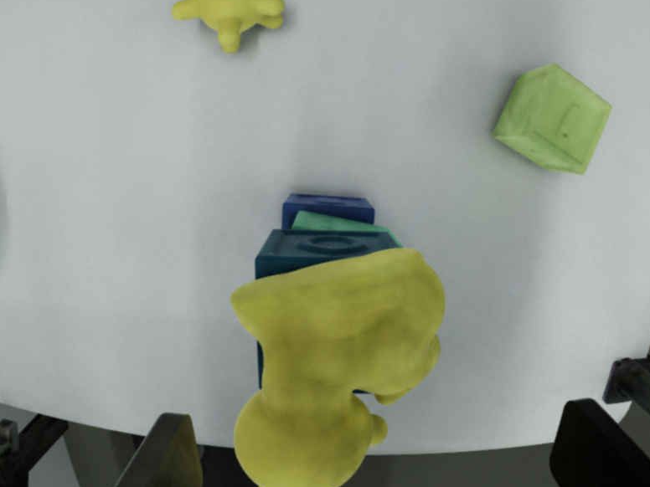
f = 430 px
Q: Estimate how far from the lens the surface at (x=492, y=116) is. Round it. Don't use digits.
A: twenty-nine centimetres
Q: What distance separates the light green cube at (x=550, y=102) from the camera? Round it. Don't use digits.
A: twenty-three centimetres
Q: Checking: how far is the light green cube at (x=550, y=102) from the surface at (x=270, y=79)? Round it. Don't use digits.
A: nineteen centimetres
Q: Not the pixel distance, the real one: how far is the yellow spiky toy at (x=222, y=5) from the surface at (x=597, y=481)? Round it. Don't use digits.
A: twenty-seven centimetres
